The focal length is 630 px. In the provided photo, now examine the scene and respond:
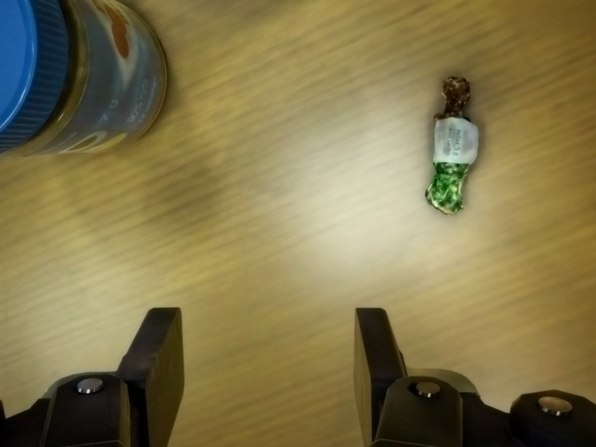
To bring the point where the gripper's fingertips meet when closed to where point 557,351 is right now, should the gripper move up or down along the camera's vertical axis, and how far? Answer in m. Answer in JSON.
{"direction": "down", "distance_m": 0.035}

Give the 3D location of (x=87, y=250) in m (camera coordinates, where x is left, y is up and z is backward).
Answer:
(0.110, -0.014, -0.328)

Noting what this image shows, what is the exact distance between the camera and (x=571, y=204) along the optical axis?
0.305 metres

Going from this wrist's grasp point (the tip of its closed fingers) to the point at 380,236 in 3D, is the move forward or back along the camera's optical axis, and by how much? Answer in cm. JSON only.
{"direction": "forward", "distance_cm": 16.5}

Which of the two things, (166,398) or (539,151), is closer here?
(166,398)

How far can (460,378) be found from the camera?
11.5cm

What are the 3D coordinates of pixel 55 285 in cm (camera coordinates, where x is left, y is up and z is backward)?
(12.8, -3.3, -33.2)

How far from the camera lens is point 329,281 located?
0.320m

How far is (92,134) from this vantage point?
0.829 ft

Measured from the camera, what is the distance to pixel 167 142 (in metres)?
0.316

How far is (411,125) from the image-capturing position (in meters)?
0.306

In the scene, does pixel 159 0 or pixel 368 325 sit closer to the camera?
pixel 368 325

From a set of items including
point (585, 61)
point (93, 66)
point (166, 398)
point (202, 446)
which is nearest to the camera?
point (166, 398)

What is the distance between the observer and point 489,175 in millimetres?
306

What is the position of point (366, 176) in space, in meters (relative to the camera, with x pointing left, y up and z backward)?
(-0.034, 0.023, -0.311)

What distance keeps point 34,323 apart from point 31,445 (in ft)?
0.856

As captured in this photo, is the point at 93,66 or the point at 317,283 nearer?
the point at 93,66

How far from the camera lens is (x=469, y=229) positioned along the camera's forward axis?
31.1 cm

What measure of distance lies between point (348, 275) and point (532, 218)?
3.71 inches

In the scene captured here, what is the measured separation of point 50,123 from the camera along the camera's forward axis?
0.708 feet

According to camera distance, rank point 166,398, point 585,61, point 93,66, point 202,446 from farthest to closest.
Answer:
point 202,446
point 585,61
point 93,66
point 166,398

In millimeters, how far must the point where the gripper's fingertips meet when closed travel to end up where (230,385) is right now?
194

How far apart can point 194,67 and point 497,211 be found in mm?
165

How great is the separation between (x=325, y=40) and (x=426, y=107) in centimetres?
5.8

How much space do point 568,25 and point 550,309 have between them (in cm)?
13.6

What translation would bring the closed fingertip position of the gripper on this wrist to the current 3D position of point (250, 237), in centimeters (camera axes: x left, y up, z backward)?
(1.8, 2.2, -17.1)

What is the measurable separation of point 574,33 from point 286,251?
17.2 cm
